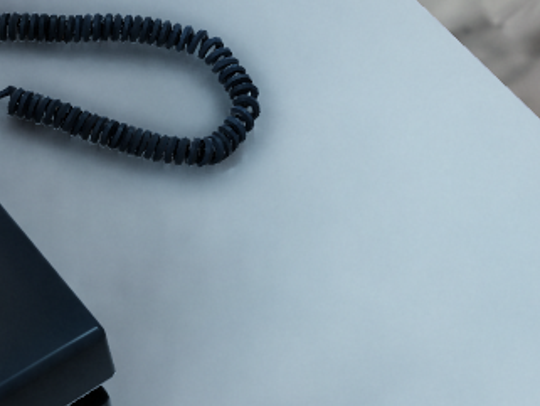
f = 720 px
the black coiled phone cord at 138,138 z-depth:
292 millimetres.
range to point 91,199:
286 millimetres.
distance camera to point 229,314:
279 millimetres.
